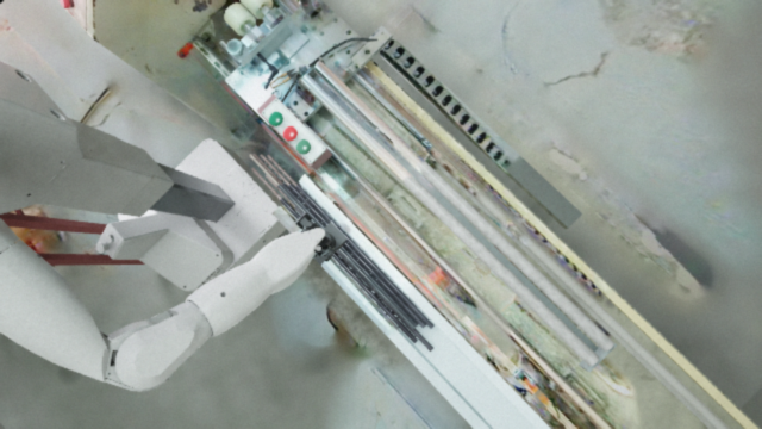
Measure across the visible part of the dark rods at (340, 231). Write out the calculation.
Real size ≈ 72.0 cm
Opposite edges: (267, 154), (432, 327)
Apparent size = sqrt((432 - 267)^2 + (327 - 154)^2) = 239 px
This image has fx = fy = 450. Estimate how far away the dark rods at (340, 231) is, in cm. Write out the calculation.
Depth = focal length * real size / apparent size = 450 * 72.0 / 239 = 135.6 cm
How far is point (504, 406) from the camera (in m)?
1.249
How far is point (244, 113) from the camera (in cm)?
216.2
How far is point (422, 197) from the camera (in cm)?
117.9
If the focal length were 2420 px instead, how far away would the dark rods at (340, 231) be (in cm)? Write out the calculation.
Depth = focal length * real size / apparent size = 2420 * 72.0 / 239 = 729.0 cm
